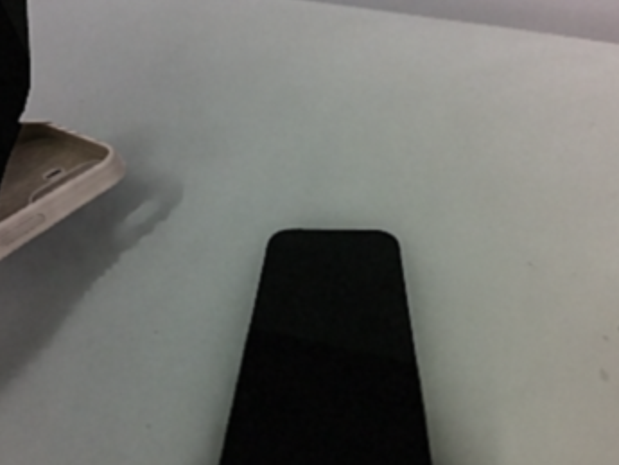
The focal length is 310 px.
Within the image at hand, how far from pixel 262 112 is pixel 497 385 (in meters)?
0.270

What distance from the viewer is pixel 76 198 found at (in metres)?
0.162

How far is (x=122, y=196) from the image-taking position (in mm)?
234

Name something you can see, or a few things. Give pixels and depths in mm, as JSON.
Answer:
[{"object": "black phone", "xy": [338, 435], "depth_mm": 100}]

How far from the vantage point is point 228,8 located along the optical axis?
17.72 inches

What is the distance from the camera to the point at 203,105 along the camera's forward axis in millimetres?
305

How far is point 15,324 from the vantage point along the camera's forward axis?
17.6 cm

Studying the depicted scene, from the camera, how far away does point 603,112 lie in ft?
0.904

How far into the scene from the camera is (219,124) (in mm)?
284

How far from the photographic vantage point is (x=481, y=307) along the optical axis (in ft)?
0.522

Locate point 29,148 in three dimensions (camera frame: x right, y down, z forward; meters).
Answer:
(-0.151, -0.043, 0.202)

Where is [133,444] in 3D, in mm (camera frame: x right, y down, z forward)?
(-73, 91, 133)

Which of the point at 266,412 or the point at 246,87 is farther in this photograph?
the point at 246,87

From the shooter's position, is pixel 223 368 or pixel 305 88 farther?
pixel 305 88

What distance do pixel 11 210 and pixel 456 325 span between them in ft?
0.724

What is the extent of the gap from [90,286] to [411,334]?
0.175 metres

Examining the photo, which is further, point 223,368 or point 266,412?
point 223,368

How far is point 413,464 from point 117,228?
0.688ft
